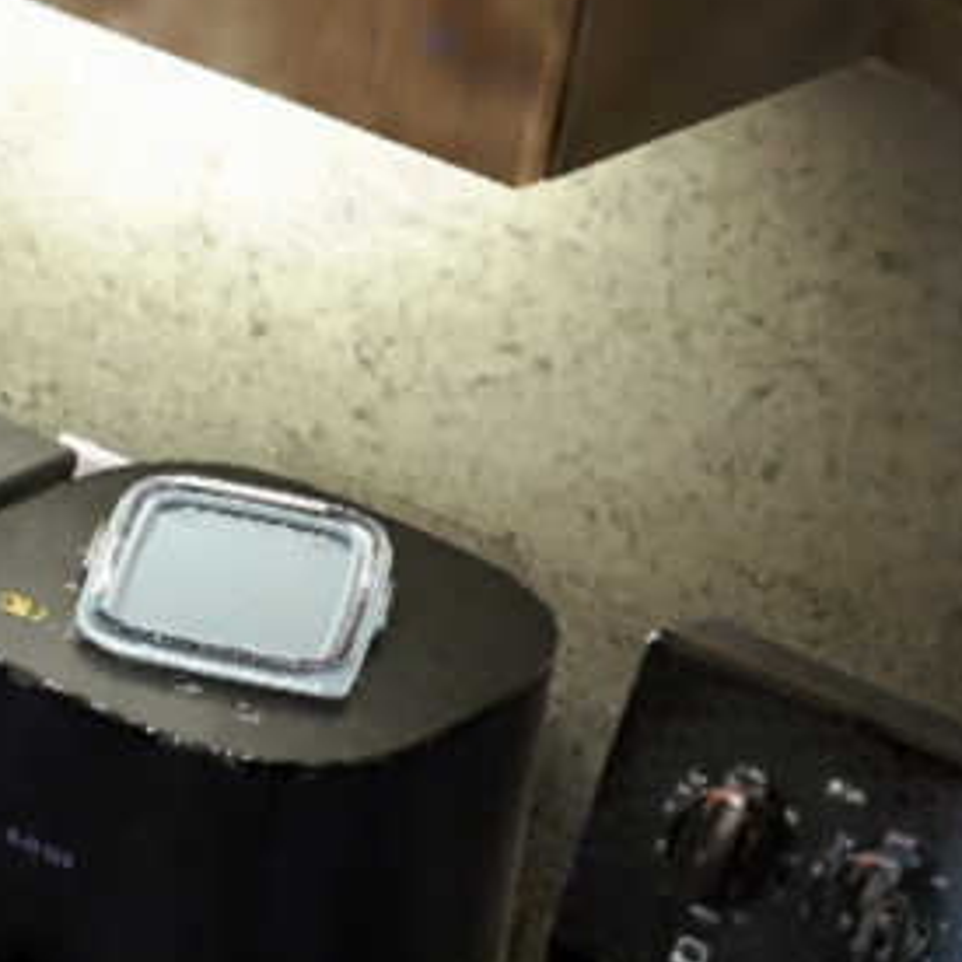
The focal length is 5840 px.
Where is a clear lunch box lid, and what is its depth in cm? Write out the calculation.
Pixel: (176, 522)
Edge pixels: (89, 552), (388, 612)
Span in pixels = √((388 - 89)² + (612 - 552)²) = 305 px
Actual span ≈ 13.7 cm
Depth = focal length × actual span / span in pixels = 5840 × 13.7 / 305 = 262.3 cm
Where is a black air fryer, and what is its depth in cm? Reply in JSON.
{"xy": [145, 844], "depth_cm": 252.0}
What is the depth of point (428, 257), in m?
2.70
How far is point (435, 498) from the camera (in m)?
2.73
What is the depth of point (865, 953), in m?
2.47
